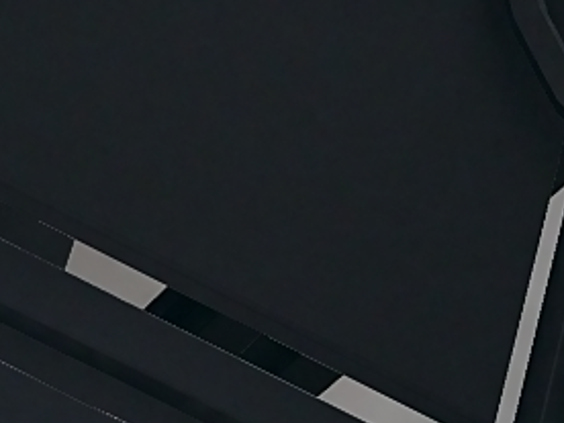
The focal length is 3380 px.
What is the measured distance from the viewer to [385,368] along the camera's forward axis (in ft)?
1.71

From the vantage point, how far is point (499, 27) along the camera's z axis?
0.56 metres

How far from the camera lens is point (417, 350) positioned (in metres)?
0.53

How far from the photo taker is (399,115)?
545mm

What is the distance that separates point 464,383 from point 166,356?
49 mm

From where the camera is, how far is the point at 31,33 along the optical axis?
519 mm

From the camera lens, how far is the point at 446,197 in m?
0.54

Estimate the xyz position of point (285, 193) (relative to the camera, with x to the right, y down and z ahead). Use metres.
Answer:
(0.000, -0.003, 0.528)

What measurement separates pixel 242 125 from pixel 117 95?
2.1 cm

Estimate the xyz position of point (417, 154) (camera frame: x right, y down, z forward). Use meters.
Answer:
(0.022, -0.009, 0.544)

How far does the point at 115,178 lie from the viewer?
0.51 meters

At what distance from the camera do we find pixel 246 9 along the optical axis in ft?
1.77

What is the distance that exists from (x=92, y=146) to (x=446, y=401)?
68 millimetres
